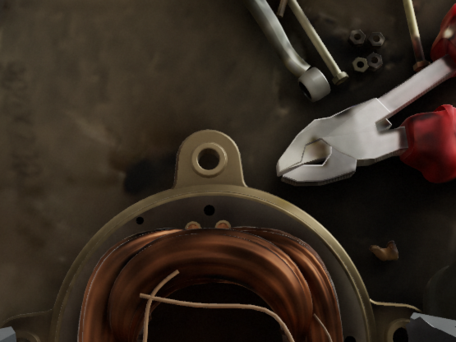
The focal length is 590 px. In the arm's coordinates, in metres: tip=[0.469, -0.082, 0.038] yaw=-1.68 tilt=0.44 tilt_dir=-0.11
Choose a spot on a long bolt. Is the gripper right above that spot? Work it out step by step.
Long bolt: at (305, 24)
Where the gripper would land: (218, 333)
Offset right in the picture ≈ 0.039 m
Offset up in the picture ≈ 0.121 m
Picture right, in the arm's axes = (cos(yaw), sin(yaw)) = (cos(-1.68), sin(-1.68)) = (-0.109, -0.994)
Picture up, in the arm's axes = (-sin(yaw), cos(yaw)) = (0.994, -0.109)
Move = offset right × picture right + offset up × picture up = 0.039 × (-0.109, -0.994) + 0.121 × (0.994, -0.109) = (0.116, -0.052) m
New position = tip + move = (0.469, -0.082) + (0.116, -0.052) = (0.585, -0.134) m
Distance to move = √(0.116² + (-0.052)²) = 0.127 m
Lined up (within 0.02 m)? 0.127 ≥ 0.02, so no
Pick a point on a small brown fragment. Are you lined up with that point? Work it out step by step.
Small brown fragment: at (386, 252)
Where the gripper would land: (218, 333)
Offset right in the picture ≈ 0.064 m
Offset up in the picture ≈ 0.027 m
Picture right, in the arm's axes = (cos(yaw), sin(yaw)) = (cos(-1.68), sin(-1.68)) = (-0.109, -0.994)
Picture up, in the arm's axes = (-sin(yaw), cos(yaw)) = (0.994, -0.109)
Move = offset right × picture right + offset up × picture up = 0.064 × (-0.109, -0.994) + 0.027 × (0.994, -0.109) = (0.020, -0.067) m
New position = tip + move = (0.469, -0.082) + (0.020, -0.067) = (0.489, -0.149) m
Distance to move = √(0.020² + (-0.067)²) = 0.070 m
Lined up (within 0.02 m)? 0.070 ≥ 0.02, so no
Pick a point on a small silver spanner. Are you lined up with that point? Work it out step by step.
Small silver spanner: at (309, 85)
Where the gripper would land: (218, 333)
Offset right in the picture ≈ 0.038 m
Offset up in the picture ≈ 0.092 m
Picture right, in the arm's axes = (cos(yaw), sin(yaw)) = (cos(-1.68), sin(-1.68)) = (-0.109, -0.994)
Picture up, in the arm's axes = (-sin(yaw), cos(yaw)) = (0.994, -0.109)
Move = offset right × picture right + offset up × picture up = 0.038 × (-0.109, -0.994) + 0.092 × (0.994, -0.109) = (0.087, -0.048) m
New position = tip + move = (0.469, -0.082) + (0.087, -0.048) = (0.556, -0.130) m
Distance to move = √(0.087² + (-0.048)²) = 0.099 m
Lined up (within 0.02 m)? 0.099 ≥ 0.02, so no
